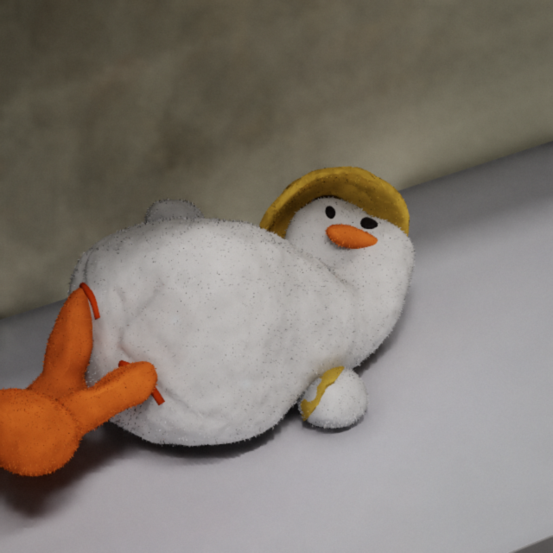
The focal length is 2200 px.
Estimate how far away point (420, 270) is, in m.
0.79
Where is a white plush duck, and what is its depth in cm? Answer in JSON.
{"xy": [265, 330], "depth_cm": 67.8}
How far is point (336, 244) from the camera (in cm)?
73.8
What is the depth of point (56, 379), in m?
0.69
